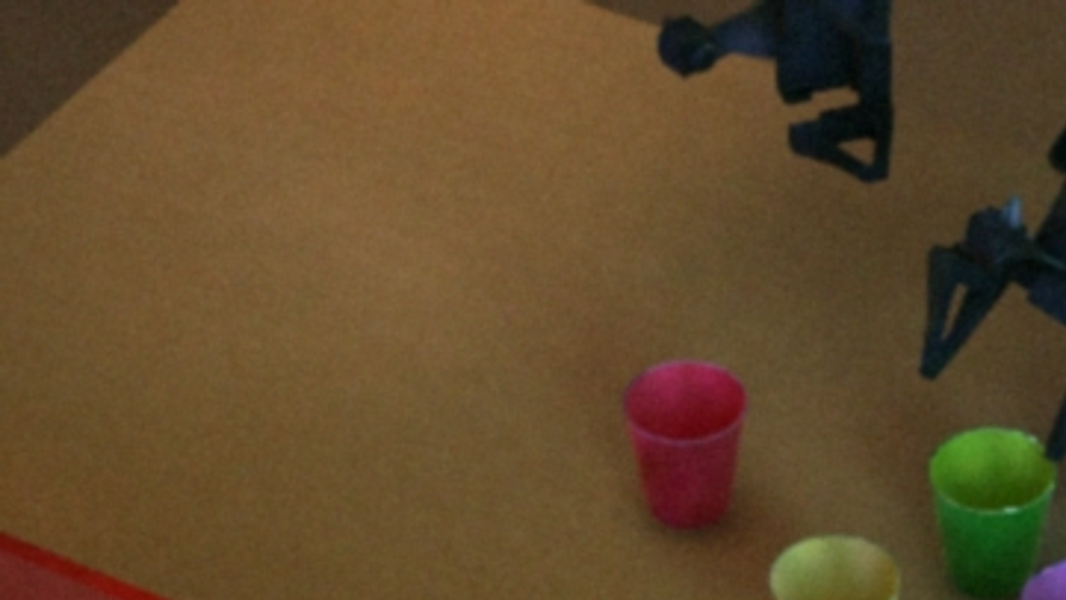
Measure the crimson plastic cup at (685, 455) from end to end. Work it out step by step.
Real size ~ 10.3 cm
Edges: (685, 360), (685, 529)
Apparent size = 529 - 360 = 169 px
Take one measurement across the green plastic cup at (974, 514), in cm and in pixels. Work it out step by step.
Real size ~ 6.4 cm
Edges: (936, 514), (1044, 514)
Apparent size = 1044 - 936 = 108 px
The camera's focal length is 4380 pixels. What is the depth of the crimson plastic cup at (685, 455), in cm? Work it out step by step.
Depth = focal length * real size / apparent size = 4380 * 10.3 / 169 = 266.9 cm
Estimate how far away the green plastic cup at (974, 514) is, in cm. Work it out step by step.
Depth = focal length * real size / apparent size = 4380 * 6.4 / 108 = 259.6 cm
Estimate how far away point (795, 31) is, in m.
2.676
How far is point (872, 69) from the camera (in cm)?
271.3
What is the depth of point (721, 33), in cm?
269.1
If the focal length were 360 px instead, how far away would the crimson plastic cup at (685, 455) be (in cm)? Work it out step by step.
Depth = focal length * real size / apparent size = 360 * 10.3 / 169 = 21.9 cm
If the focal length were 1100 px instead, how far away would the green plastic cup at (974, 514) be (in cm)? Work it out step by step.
Depth = focal length * real size / apparent size = 1100 * 6.4 / 108 = 65.2 cm
